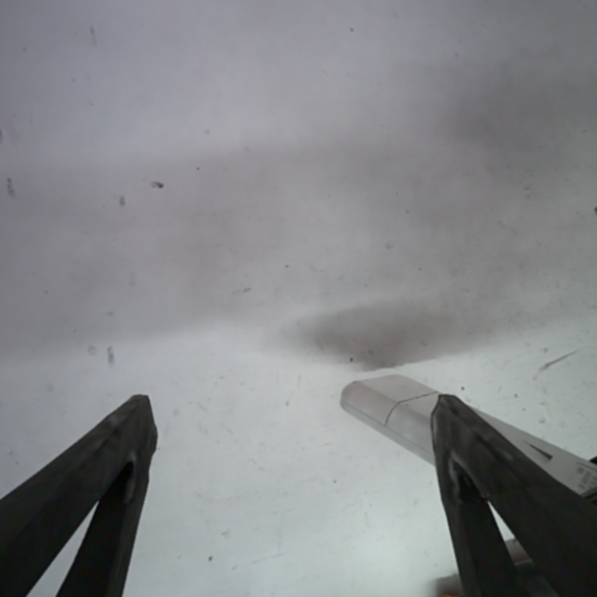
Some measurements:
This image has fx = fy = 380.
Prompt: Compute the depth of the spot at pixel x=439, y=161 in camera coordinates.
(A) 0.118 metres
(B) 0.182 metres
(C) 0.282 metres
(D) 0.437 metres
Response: C

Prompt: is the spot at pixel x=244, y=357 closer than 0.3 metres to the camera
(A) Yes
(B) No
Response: A

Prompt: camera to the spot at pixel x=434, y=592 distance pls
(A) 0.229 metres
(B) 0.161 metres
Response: A

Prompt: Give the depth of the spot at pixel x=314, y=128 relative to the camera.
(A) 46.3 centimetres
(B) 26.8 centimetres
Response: B

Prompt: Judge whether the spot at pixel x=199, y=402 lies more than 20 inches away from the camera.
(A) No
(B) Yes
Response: A

